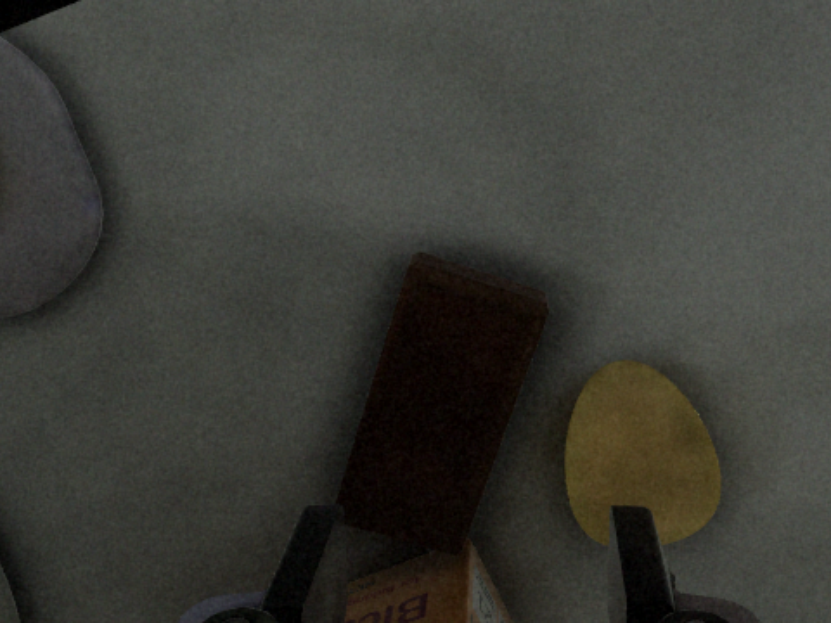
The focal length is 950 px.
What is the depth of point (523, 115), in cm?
20.3
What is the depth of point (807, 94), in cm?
20.2
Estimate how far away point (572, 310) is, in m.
0.218
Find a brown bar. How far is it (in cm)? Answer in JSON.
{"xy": [475, 374], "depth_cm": 21.2}
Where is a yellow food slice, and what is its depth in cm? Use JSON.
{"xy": [651, 464], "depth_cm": 22.1}
